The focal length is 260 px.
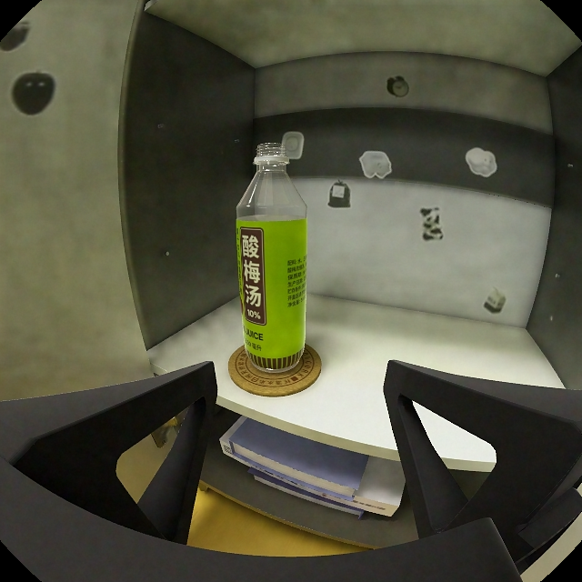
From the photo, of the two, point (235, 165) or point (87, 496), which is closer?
point (87, 496)

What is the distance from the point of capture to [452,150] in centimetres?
29.6

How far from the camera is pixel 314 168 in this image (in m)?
0.395

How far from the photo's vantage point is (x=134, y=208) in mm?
244

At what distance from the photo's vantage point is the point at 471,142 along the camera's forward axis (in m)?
0.278

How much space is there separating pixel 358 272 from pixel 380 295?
0.175 feet

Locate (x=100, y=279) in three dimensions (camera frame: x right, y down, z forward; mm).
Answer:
(-175, -10, 198)

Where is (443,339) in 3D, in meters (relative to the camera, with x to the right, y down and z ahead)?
(0.208, 0.067, 0.316)

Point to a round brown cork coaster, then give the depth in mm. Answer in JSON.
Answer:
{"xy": [258, 386], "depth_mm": 235}

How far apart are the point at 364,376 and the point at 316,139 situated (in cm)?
35.5

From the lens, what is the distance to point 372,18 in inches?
7.74

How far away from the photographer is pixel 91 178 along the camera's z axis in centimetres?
16.9

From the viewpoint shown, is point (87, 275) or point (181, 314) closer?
point (87, 275)

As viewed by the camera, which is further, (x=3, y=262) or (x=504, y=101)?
(x=504, y=101)

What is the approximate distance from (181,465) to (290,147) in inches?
17.55

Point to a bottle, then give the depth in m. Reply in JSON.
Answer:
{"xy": [268, 251], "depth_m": 0.204}

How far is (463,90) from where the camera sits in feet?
0.833

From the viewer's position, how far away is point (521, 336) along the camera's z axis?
30.4 centimetres

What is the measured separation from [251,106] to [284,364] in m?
0.431
